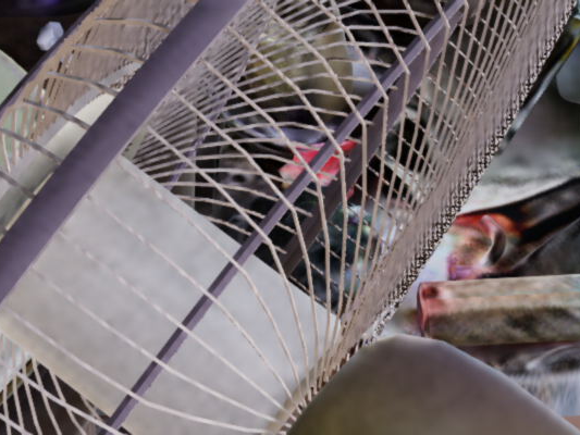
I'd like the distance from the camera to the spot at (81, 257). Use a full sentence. Looking through the camera, the spot at (81, 257) is about 698mm away.
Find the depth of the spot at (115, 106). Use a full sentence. The depth of the spot at (115, 106) is 492mm.
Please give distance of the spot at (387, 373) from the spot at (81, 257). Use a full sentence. Measured in 3D, the distance from the spot at (387, 373) to the spot at (81, 257) is 115mm.
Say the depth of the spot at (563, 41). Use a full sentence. From the viewpoint of this photo, the spot at (563, 41) is 1246mm away.
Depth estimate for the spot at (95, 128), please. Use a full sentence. The z-distance from the camera to the spot at (95, 128) is 490mm.
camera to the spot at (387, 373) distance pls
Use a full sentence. The camera sees the spot at (387, 373) at a depth of 687mm.
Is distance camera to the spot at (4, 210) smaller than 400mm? no
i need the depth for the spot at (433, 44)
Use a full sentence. The spot at (433, 44) appears at a camera distance of 915mm.
